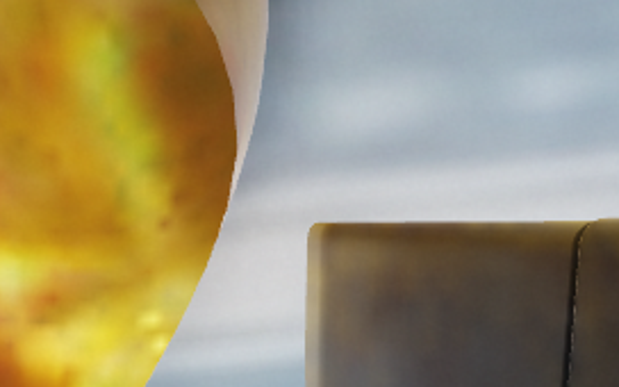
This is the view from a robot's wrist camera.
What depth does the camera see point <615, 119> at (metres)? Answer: 0.14 metres
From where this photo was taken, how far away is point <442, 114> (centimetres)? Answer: 13 centimetres
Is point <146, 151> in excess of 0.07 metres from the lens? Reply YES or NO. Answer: YES
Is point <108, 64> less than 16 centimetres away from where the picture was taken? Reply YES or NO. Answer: YES
